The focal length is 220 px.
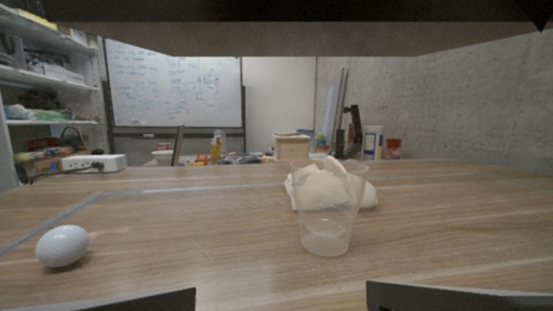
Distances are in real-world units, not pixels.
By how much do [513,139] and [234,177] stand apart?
3.255 feet

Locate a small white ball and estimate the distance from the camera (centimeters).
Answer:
[56,251], 22.0 centimeters

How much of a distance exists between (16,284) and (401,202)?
0.551 m

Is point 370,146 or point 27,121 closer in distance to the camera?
point 370,146

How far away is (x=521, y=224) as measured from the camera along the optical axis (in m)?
0.347

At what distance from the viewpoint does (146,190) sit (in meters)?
0.494

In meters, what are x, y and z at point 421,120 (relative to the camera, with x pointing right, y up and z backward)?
(0.773, 0.184, -1.163)

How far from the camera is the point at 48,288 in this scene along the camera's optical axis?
20.5cm

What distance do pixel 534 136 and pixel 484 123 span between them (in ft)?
0.532

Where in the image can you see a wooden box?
[284, 150]

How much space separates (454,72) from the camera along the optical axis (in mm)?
989

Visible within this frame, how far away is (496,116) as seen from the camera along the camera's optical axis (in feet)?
2.737

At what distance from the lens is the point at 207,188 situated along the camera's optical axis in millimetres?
512

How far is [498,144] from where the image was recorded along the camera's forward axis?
82.8 cm

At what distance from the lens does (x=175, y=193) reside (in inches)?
18.78

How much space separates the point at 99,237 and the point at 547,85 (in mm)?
1224

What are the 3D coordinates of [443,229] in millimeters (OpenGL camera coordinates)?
(253, -113, -329)

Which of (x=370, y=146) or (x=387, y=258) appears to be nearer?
(x=387, y=258)

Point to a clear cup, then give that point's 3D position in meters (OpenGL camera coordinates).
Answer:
[316, 193], at (0.043, -0.041, -0.234)

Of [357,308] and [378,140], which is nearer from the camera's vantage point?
[357,308]
